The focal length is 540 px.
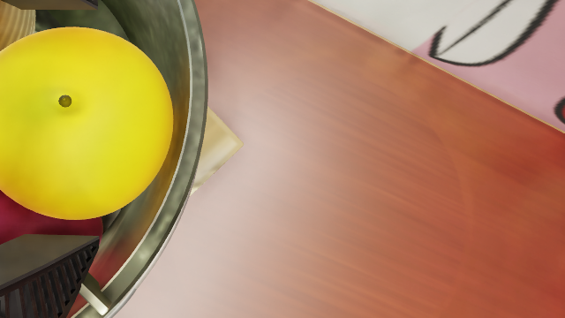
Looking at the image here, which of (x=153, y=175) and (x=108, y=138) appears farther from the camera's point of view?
(x=153, y=175)

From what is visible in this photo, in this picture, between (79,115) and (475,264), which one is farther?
(475,264)

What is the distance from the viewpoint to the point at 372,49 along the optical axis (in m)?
0.405

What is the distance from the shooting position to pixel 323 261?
0.378 meters

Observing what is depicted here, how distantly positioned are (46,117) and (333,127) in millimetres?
237

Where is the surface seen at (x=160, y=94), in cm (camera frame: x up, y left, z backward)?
(2.4, 4.6, -20.5)

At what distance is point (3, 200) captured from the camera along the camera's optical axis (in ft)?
0.711

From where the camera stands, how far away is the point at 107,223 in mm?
270

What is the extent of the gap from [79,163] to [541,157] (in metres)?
0.364

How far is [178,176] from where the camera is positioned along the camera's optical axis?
0.203m

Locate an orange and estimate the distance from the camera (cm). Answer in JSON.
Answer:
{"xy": [116, 132], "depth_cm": 19.0}

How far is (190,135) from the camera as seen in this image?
0.206 meters

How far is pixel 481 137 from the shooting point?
0.417 meters

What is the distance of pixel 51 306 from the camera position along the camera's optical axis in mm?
159

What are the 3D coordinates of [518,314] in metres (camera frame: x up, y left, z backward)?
(-0.116, -0.177, -0.407)

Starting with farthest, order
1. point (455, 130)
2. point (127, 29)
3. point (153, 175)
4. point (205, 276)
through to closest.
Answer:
1. point (455, 130)
2. point (205, 276)
3. point (127, 29)
4. point (153, 175)

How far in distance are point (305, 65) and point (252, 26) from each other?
0.047 m

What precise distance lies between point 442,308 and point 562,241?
0.115 m
